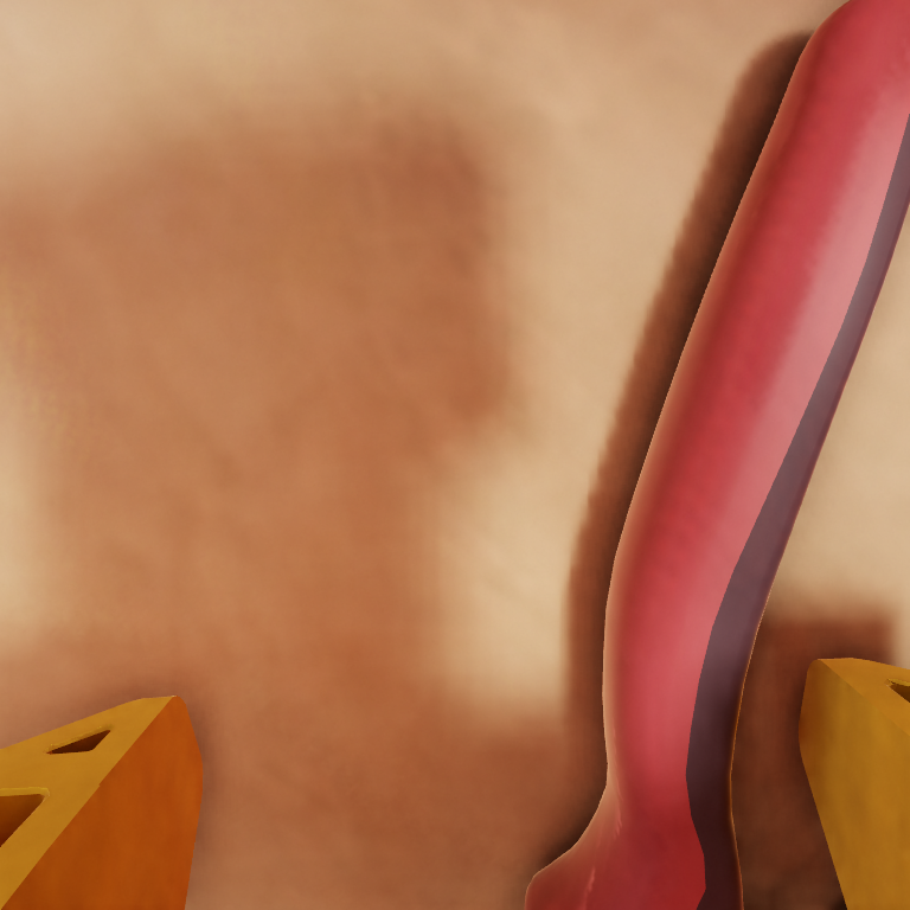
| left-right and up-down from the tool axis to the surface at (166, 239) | 38 mm to the left, then 48 mm up |
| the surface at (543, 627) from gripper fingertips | 13 mm |
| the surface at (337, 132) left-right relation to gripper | left |
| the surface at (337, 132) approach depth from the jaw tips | 29 mm |
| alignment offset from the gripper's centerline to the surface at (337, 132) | 18 mm to the left, then 59 mm up |
